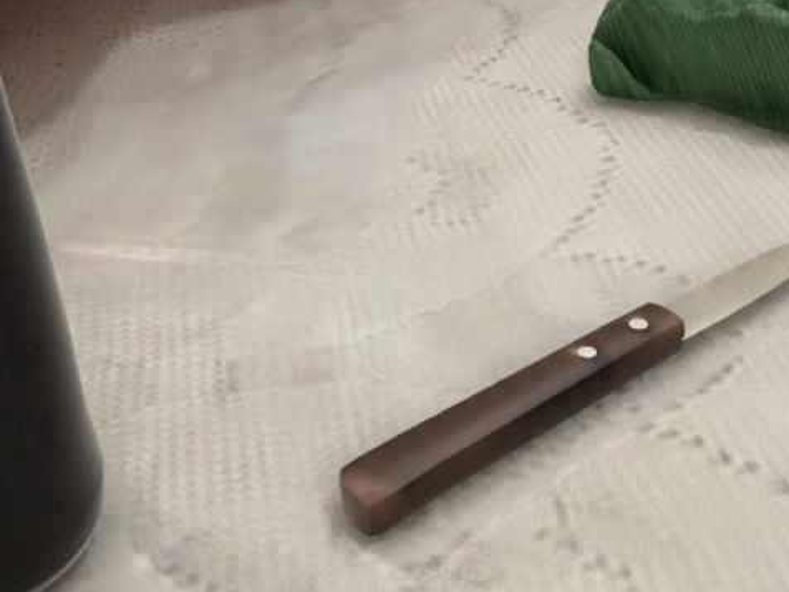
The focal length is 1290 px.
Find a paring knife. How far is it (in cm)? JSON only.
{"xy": [423, 478], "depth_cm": 28.5}
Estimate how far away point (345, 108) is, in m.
0.469
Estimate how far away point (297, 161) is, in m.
0.436
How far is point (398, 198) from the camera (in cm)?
41.2
